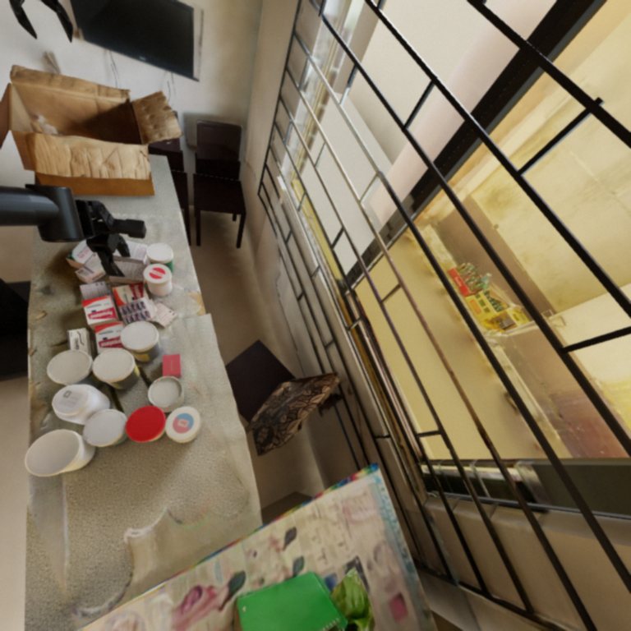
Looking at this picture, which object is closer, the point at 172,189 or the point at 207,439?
the point at 207,439

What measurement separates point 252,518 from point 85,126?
1562mm

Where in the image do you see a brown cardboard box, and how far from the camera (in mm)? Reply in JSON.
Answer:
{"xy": [108, 114], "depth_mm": 1036}

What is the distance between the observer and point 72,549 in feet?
1.97

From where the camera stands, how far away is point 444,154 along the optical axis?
800 mm

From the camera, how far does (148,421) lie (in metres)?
0.67

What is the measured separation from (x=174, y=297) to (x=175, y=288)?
0.118 ft

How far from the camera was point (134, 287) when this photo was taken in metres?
0.88

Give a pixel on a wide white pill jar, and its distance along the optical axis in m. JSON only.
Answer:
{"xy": [84, 402], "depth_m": 0.618}

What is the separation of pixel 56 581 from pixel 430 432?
3.375 feet

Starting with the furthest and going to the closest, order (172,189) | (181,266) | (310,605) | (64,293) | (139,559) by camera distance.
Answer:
1. (172,189)
2. (181,266)
3. (64,293)
4. (139,559)
5. (310,605)

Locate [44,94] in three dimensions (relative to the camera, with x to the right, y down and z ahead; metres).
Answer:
(-0.967, -0.788, 0.926)

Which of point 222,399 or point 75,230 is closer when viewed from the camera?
point 75,230

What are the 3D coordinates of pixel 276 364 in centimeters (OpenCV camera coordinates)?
(-24.8, 31.1, 164.8)

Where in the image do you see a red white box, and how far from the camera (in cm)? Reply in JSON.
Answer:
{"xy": [101, 308], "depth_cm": 81.5}

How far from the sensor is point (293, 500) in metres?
1.52

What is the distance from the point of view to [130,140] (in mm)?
1142

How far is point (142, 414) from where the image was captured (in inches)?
26.54

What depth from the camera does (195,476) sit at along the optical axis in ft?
2.43

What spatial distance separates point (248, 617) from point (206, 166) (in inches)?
98.94
